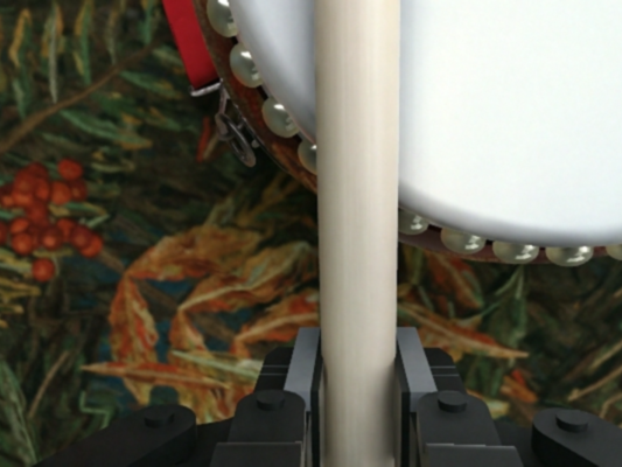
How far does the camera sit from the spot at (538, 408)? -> The spot at (538, 408) sits about 270 millimeters away.
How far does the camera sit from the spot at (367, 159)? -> The spot at (367, 159) sits about 121 millimeters away.
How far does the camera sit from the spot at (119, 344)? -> The spot at (119, 344) sits about 273 millimeters away.
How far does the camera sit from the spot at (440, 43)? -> The spot at (440, 43) sits about 132 millimeters away.
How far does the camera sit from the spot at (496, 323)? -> The spot at (496, 323) sits about 263 millimeters away.
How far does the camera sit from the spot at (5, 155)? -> The spot at (5, 155) sits about 259 millimeters away.
